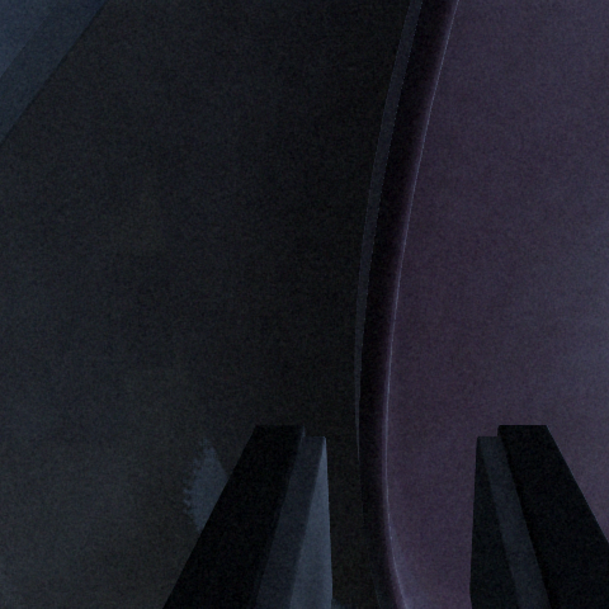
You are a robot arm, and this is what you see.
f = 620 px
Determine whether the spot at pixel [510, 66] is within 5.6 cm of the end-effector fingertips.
no
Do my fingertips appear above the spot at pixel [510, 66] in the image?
no
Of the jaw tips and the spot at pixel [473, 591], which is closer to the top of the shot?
the jaw tips
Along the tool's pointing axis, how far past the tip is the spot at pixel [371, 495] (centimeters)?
1.1 cm
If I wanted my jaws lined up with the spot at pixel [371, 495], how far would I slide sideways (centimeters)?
left: 0.5 cm
